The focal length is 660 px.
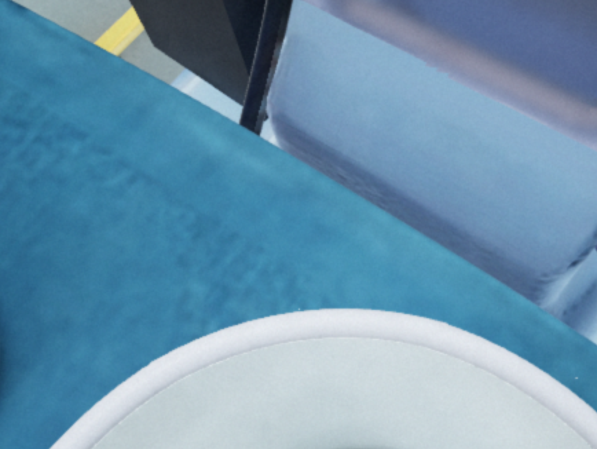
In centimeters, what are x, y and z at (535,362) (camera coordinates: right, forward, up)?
(6.7, 17.9, -3.9)

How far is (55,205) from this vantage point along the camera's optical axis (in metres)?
0.22

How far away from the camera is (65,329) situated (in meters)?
0.20

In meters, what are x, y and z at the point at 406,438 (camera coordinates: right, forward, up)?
(0.019, 0.113, -0.037)

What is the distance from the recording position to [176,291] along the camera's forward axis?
203mm

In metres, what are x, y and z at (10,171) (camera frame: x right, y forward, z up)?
(-0.091, 0.227, 0.017)

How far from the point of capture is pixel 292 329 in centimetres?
6.3

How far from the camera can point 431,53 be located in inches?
15.91

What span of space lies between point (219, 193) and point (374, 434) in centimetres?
11.5

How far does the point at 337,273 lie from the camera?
0.648 ft

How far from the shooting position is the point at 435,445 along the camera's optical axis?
0.348ft

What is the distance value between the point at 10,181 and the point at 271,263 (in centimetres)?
8.9

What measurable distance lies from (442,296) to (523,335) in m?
0.03

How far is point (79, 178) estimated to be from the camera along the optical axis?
0.22 meters

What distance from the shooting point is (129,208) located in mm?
216
